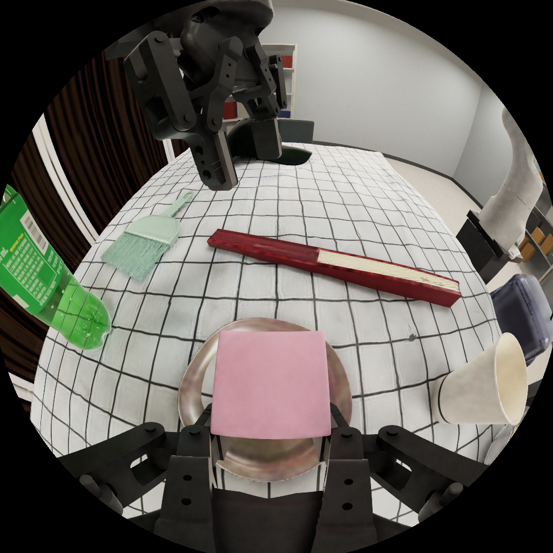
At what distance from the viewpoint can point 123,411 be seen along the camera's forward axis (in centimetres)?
11.0

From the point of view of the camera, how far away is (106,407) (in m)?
0.107

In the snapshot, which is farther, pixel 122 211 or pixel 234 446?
pixel 122 211

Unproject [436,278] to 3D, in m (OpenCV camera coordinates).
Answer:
(0.192, 0.002, 0.181)

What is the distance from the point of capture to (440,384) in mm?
121

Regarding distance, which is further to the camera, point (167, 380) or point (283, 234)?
point (283, 234)

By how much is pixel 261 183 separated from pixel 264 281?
0.765 feet

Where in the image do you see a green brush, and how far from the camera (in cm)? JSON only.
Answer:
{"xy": [161, 235], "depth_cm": 23.9}

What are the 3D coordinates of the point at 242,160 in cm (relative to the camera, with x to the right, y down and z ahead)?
(-8.5, -29.3, 43.3)

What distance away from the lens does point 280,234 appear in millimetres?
252

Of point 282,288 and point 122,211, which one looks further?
point 122,211

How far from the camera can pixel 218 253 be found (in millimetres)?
231

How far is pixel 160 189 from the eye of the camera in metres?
0.348

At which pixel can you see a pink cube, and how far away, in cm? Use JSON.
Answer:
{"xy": [276, 369], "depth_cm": 7.9}

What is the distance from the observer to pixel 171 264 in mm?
220

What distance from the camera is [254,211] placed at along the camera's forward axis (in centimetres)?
28.5

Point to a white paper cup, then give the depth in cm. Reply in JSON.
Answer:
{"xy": [472, 382], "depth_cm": 7.9}

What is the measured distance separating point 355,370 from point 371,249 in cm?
15.9

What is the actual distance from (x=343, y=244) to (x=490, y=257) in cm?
45.9

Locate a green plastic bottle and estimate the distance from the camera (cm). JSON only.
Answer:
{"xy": [79, 322], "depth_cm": 11.3}

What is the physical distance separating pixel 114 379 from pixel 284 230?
0.874 ft
